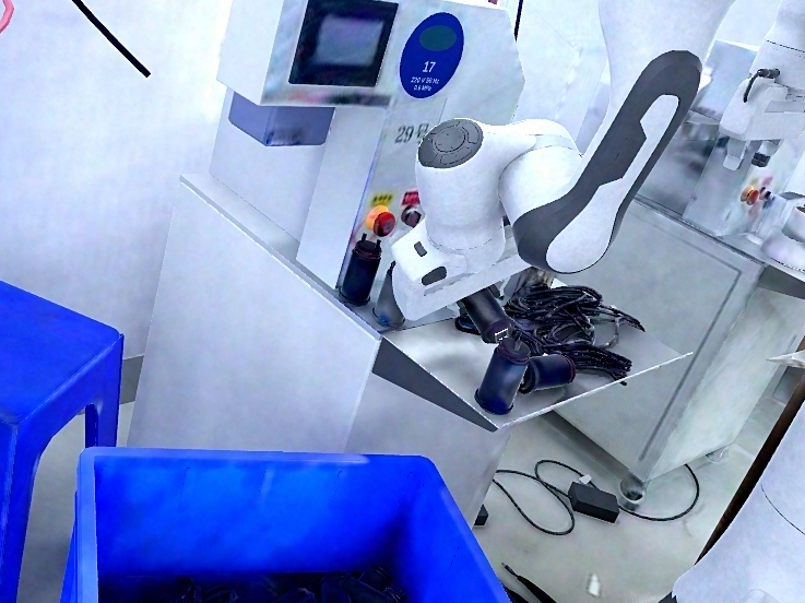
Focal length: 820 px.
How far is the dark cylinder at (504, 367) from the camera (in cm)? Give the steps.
Real size ≈ 10.2 cm
Edge pixels: (489, 412), (518, 330)
Size in the image = √((518 - 489)² + (412 - 330)²) = 87 px
Distance from the camera = focal length · real size / size in the image = 820 · 10.2 / 87 = 96.1 cm
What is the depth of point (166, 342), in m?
1.492
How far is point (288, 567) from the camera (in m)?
1.059
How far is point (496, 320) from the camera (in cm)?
100.9
